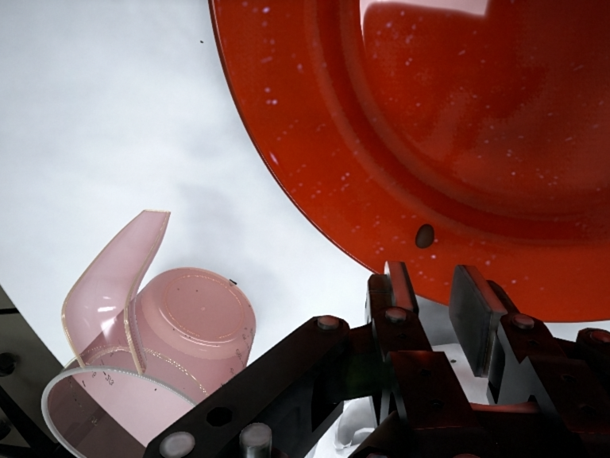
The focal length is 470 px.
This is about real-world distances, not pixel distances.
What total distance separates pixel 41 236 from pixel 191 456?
0.241 metres

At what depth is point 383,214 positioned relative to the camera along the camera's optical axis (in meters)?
0.198

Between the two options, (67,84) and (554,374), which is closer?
(554,374)

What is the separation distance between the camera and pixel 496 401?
121 mm

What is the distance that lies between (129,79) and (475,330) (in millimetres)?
182

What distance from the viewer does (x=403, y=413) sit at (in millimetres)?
84

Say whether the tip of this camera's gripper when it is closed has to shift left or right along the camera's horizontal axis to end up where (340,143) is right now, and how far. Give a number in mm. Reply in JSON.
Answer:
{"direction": "left", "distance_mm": 29}

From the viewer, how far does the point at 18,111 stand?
239 mm

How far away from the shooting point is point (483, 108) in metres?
0.181

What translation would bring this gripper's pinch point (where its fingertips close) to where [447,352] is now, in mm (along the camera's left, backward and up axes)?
(-29, -67, -42)

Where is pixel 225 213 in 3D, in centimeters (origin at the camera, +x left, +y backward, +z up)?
(4.1, -24.7, 0.8)

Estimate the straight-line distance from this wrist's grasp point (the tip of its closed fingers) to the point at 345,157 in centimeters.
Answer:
6.1

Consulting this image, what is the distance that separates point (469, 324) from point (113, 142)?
0.188 m

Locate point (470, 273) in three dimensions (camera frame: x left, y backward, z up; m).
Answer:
(-0.055, -0.151, -0.015)

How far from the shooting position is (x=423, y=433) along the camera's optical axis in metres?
0.074

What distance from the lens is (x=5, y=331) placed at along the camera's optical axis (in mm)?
1521

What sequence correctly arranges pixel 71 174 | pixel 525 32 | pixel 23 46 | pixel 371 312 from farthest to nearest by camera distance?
pixel 71 174 → pixel 23 46 → pixel 525 32 → pixel 371 312

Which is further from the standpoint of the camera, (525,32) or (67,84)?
(67,84)

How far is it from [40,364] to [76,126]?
5.279ft

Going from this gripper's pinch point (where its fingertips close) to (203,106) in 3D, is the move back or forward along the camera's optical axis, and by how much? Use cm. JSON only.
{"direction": "forward", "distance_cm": 5.1}

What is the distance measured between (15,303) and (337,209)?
0.236 m

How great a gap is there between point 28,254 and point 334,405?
0.241m

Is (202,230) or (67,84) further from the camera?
(202,230)

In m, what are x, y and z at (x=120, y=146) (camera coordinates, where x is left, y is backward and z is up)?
(0.090, -0.238, 0.040)

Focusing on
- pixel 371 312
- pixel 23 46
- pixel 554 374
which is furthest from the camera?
pixel 23 46

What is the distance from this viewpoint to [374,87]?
18.8cm

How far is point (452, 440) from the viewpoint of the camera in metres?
0.072
